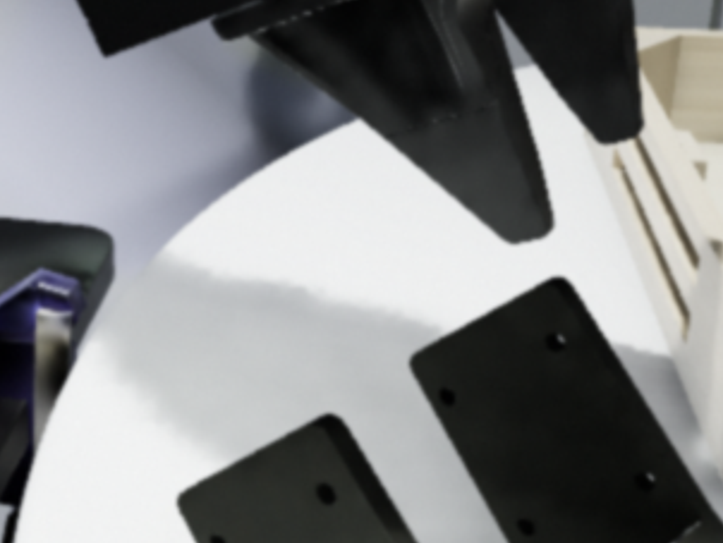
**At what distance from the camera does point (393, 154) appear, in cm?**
Around 65.0 centimetres

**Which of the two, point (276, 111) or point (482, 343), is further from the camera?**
Point (276, 111)

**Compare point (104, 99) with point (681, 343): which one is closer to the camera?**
Point (681, 343)

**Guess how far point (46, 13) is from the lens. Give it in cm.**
Around 155.6 centimetres

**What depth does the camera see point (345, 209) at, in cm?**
Around 59.4 centimetres

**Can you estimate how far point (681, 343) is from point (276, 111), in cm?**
Around 103.8 centimetres

